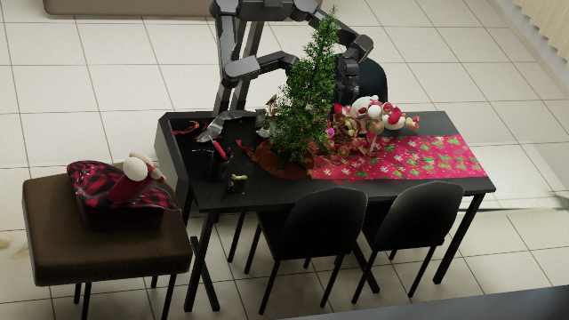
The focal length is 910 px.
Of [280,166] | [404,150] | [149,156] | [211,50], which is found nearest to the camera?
[280,166]

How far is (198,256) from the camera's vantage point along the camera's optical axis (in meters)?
4.248

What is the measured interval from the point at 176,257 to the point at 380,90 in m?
1.655

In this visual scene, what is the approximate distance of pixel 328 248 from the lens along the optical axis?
438.7 cm

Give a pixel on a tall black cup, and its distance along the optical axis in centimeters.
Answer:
(218,169), 410.6 centimeters

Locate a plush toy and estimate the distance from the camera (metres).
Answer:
[132, 186], 3.904 metres

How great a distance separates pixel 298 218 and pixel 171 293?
2.314 ft

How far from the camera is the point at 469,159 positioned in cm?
469.5

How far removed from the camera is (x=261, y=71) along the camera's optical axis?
4277mm

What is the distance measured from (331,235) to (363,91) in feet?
3.568

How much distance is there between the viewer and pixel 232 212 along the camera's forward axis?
411.5cm

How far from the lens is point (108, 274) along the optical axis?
400.3 centimetres

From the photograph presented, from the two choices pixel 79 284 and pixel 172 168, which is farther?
pixel 172 168

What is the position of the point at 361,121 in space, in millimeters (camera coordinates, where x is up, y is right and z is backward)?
(192, 382, -4536)

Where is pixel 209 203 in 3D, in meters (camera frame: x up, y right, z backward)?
(-0.190, -0.332, -4.030)

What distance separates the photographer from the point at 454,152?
471.2cm

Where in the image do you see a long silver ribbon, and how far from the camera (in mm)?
[215, 132], 4345 mm

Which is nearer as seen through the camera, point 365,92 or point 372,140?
point 372,140

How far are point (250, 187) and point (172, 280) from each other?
565mm

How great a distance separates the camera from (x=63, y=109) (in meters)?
5.447
